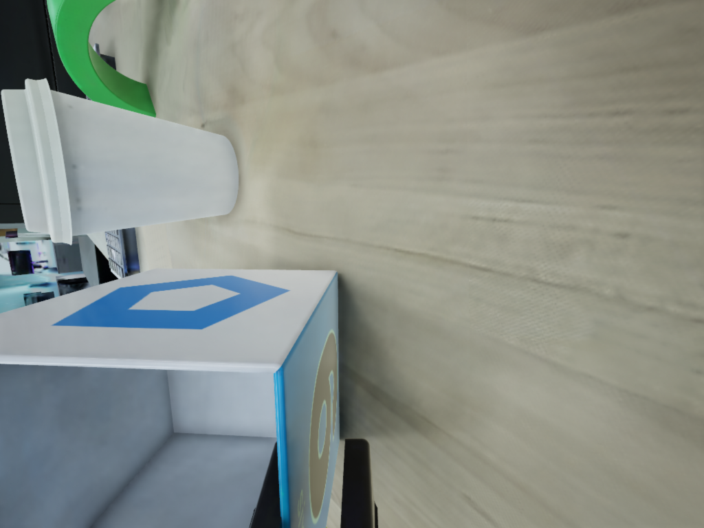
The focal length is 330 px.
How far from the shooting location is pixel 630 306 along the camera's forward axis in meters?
0.078

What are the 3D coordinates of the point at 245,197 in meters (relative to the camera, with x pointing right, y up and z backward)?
(-0.069, 0.043, -0.210)

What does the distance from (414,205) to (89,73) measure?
1.008 feet

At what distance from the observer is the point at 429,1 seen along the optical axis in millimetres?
104

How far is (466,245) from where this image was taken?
0.106 meters

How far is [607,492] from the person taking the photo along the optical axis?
0.282 ft

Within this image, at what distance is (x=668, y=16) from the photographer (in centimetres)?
6.7

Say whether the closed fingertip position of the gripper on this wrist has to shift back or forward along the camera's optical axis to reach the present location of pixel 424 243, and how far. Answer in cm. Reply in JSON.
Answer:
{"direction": "forward", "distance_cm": 2.1}

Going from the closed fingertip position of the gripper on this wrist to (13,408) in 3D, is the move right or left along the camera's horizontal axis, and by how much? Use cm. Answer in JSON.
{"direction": "left", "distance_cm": 9.2}

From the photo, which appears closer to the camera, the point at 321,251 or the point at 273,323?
the point at 273,323

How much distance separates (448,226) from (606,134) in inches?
1.82

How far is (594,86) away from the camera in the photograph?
7.7 cm

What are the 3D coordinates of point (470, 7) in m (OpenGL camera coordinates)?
(0.035, 0.075, -0.095)

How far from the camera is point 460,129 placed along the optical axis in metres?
0.102

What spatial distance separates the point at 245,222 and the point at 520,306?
172 millimetres

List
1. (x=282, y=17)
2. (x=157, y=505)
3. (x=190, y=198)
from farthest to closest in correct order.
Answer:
(x=190, y=198) → (x=282, y=17) → (x=157, y=505)

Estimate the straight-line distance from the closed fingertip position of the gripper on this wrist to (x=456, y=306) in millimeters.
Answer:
65

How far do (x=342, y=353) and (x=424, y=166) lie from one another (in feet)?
0.312

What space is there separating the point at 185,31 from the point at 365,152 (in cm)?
21.6

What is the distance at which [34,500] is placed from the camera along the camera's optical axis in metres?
0.102

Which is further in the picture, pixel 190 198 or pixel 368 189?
pixel 190 198

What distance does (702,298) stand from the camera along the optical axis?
0.069 meters

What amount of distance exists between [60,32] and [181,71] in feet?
0.257

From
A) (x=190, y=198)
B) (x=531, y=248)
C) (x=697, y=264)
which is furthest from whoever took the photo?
(x=190, y=198)

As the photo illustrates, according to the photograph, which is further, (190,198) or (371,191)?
(190,198)

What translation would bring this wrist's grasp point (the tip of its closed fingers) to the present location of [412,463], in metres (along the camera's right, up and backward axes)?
(0.033, -0.022, -0.038)

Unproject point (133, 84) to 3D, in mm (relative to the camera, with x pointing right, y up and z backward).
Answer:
(-213, 175, -319)
